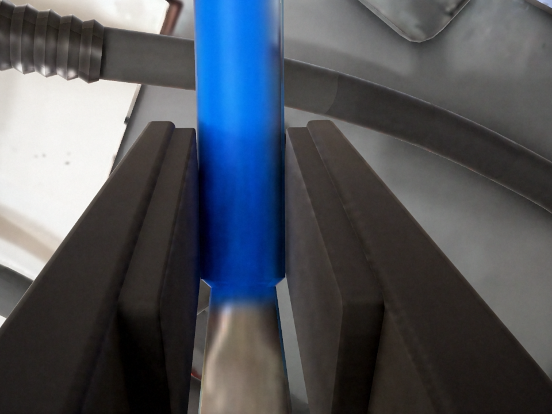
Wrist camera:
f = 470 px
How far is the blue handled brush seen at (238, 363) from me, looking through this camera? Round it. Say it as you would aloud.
seven centimetres

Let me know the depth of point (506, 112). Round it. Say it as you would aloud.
twenty-one centimetres

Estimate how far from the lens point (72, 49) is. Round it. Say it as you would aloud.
twelve centimetres

